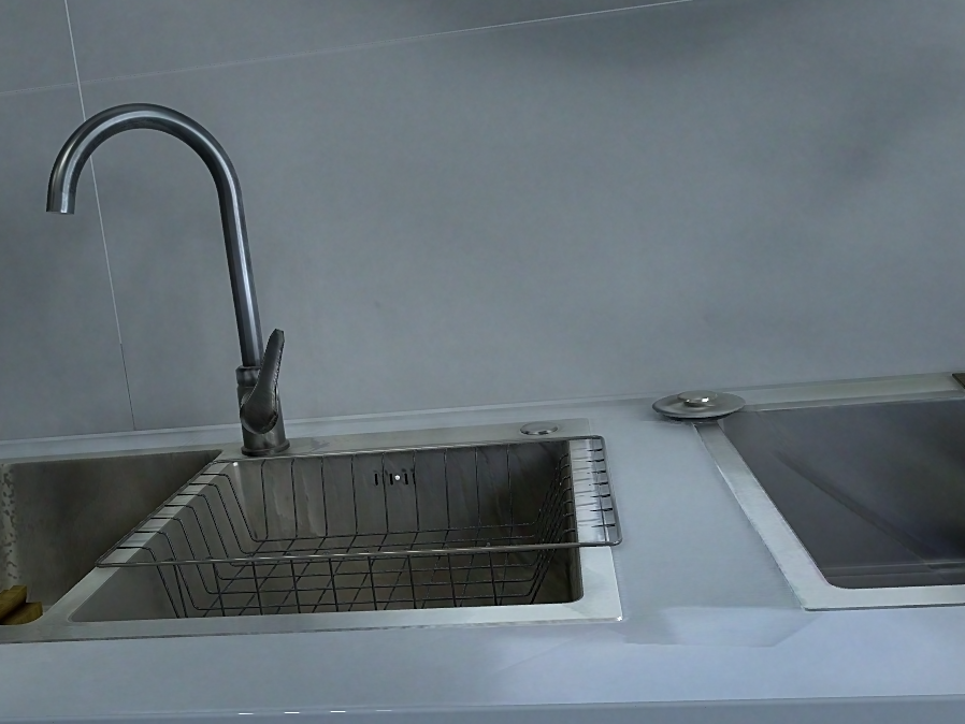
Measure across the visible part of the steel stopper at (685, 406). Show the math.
Real size ≈ 8.6 cm
Edges: (652, 406), (743, 406)
Size in the image = 743 - 652 = 91 px
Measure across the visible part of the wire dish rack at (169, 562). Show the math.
Real size ≈ 39.5 cm
Edges: (109, 549), (618, 516)
Size in the image = √((618 - 109)² + (549 - 516)²) = 510 px
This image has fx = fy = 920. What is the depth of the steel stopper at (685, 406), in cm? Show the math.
Distance = focal length × real size / size in the image = 920 × 8.6 / 91 = 86.9 cm
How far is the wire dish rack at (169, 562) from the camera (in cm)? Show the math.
Distance = focal length × real size / size in the image = 920 × 39.5 / 510 = 71.3 cm
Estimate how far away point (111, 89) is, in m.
1.03
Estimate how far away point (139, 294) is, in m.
1.07
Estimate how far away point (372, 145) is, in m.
1.00
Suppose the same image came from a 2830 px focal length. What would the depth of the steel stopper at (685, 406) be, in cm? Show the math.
Distance = focal length × real size / size in the image = 2830 × 8.6 / 91 = 267.5 cm
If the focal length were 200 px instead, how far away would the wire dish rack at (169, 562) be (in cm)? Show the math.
Distance = focal length × real size / size in the image = 200 × 39.5 / 510 = 15.5 cm
